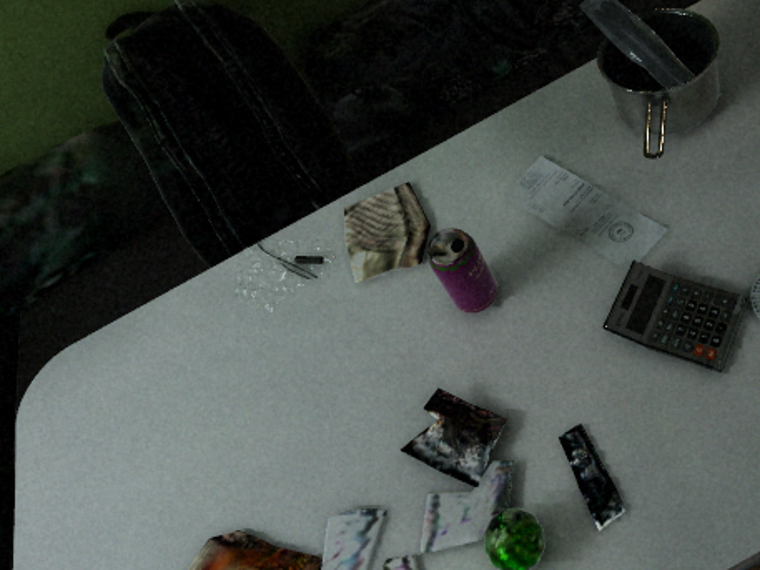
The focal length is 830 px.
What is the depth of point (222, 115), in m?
1.46
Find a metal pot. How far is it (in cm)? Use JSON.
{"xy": [669, 120], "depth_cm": 117.8}
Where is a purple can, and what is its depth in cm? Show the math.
Position in the image: (459, 268)
Edges: (440, 282), (483, 258)
Span in the image = √((483 − 440)² + (282 − 258)²) = 49 px
Real span ≈ 6.4 cm
Distance from the camera = focal length × real span ÷ span in the image = 830 × 6.4 ÷ 49 = 108.4 cm
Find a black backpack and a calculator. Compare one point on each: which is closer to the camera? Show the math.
Black backpack: pixel (212, 145), depth ≈ 145.2 cm
Calculator: pixel (679, 316), depth ≈ 100.6 cm
Depths: 100.6 < 145.2
Closer: calculator
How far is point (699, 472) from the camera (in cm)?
89.8
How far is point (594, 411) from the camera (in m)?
0.98
